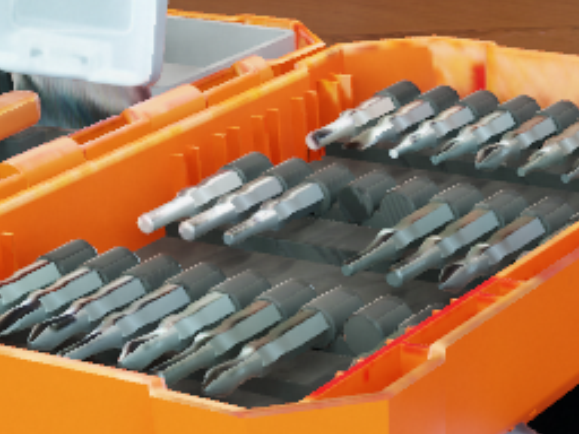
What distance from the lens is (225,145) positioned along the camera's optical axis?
366mm

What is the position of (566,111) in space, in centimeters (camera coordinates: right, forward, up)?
(4.4, 37.6, 1.7)

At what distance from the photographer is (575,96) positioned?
384 millimetres

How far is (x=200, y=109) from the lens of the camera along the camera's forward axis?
0.366 meters

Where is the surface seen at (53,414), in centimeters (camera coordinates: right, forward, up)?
(-2.7, 27.6, -2.3)

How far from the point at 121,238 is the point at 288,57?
58 millimetres

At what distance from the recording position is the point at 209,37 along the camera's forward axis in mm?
416

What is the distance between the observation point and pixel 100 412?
271 millimetres

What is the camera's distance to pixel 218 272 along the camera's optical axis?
1.039 ft

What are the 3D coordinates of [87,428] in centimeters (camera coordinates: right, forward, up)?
(-2.3, 27.3, -2.4)

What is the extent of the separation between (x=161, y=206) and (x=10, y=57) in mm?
55

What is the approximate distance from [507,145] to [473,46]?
0.117 feet

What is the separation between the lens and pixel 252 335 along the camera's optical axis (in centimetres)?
29.9

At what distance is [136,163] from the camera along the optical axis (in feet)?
1.154

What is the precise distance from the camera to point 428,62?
0.400 meters
